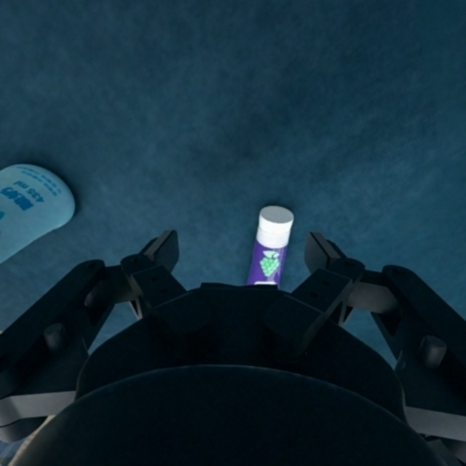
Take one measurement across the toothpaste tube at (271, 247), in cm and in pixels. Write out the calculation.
Real span: about 3.3 cm
Edge pixels: (255, 244), (286, 250)
Span in the image = sqrt((286 - 255)^2 + (250 - 244)^2) = 32 px
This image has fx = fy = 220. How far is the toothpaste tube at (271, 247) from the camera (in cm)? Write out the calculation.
Depth = focal length * real span / span in the image = 220 * 3.3 / 32 = 22.7 cm
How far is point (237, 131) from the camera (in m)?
0.197
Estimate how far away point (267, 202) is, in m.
0.233
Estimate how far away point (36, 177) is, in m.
0.202
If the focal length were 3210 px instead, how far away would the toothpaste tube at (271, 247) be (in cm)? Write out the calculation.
Depth = focal length * real span / span in the image = 3210 * 3.3 / 32 = 331.0 cm
